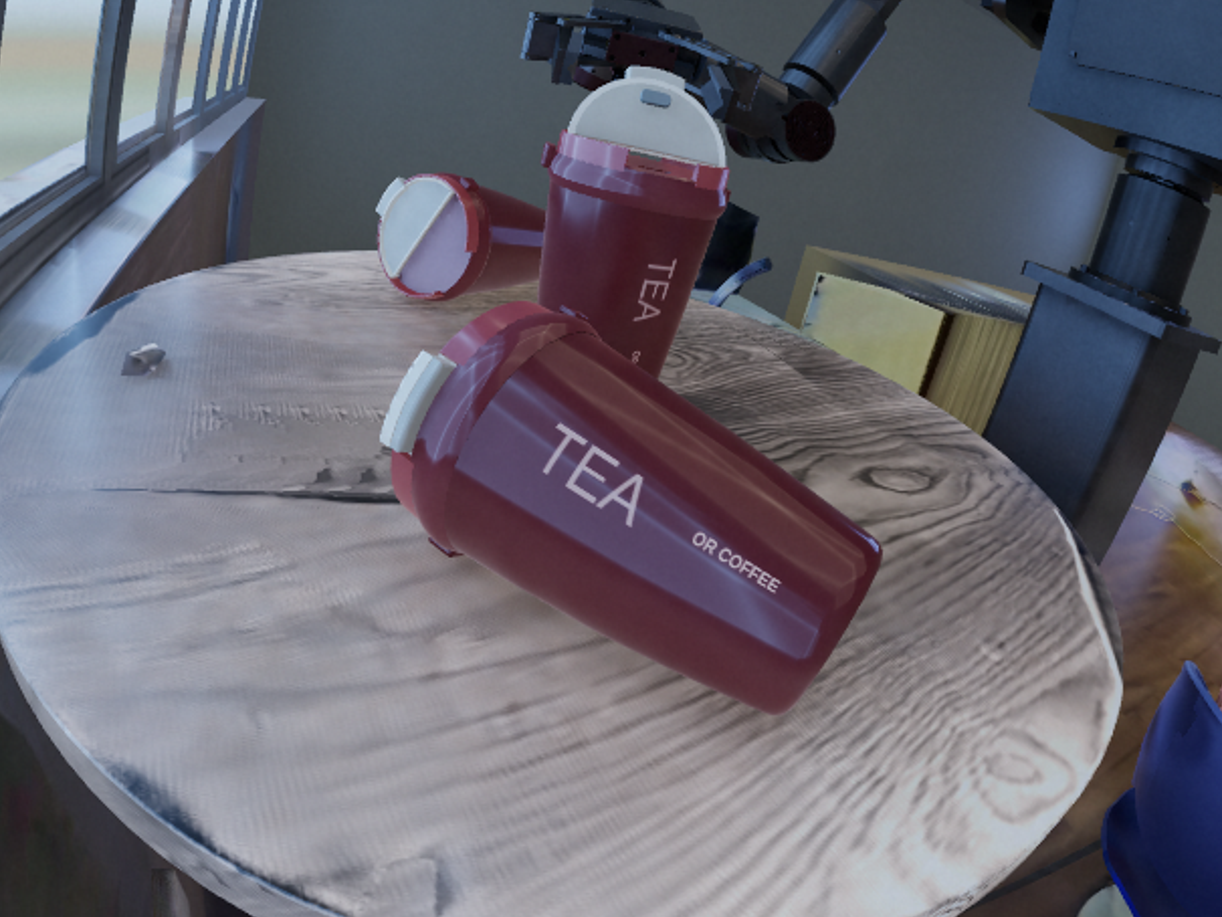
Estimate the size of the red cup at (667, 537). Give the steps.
True size ≈ 11.3 cm
Edges: (482, 414), (833, 648)
Apparent size = √((833 - 482)² + (648 - 414)²) = 422 px
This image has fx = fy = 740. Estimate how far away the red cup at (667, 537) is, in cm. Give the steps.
Distance from the camera = focal length · true size / apparent size = 740 · 11.3 / 422 = 19.8 cm
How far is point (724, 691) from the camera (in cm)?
19.6
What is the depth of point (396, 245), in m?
0.48
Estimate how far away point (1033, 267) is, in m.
0.63
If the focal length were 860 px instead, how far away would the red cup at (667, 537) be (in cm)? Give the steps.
Distance from the camera = focal length · true size / apparent size = 860 · 11.3 / 422 = 23.0 cm
